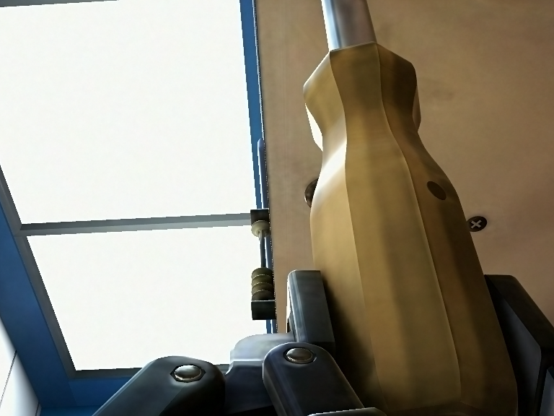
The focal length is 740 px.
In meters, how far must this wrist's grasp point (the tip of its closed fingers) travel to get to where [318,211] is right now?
0.029

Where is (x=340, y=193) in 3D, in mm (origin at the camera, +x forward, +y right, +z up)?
(170, 15, 3)

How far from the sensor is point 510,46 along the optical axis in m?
0.355

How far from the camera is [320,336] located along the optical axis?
0.134 m

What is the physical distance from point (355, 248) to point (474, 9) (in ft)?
0.736

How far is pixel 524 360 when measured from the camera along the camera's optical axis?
5.50 inches

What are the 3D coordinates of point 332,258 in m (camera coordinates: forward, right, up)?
(0.161, 0.012, -0.011)

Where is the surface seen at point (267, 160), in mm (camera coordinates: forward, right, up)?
(398, -5, 25)

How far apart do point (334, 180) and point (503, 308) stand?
4.9cm

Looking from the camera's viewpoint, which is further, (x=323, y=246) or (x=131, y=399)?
(x=323, y=246)

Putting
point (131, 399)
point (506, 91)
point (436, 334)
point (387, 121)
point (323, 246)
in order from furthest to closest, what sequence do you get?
1. point (506, 91)
2. point (387, 121)
3. point (323, 246)
4. point (436, 334)
5. point (131, 399)

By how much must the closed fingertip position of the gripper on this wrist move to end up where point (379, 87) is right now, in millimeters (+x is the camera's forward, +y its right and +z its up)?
(31, 0, 56)

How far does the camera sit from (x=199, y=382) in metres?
0.114

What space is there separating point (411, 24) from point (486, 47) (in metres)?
0.039

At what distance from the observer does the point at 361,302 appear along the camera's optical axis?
145mm

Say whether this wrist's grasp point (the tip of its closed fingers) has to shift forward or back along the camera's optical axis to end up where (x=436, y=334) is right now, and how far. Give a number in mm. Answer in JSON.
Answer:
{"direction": "back", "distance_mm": 35}

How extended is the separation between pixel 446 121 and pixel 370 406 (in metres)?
0.274

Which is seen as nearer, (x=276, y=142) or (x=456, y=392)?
(x=456, y=392)

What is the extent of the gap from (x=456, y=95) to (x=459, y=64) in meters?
0.018

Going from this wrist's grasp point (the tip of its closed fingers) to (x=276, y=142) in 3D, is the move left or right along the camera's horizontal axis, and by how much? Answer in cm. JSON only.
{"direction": "left", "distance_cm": 2.8}

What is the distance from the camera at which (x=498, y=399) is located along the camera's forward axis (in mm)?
132

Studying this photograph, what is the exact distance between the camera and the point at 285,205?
42.0 centimetres

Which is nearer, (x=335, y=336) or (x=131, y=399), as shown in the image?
(x=131, y=399)

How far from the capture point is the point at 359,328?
5.58 inches

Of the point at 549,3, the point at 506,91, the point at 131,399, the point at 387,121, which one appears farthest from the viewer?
the point at 506,91

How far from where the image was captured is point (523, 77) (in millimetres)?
367

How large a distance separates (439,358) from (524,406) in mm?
22
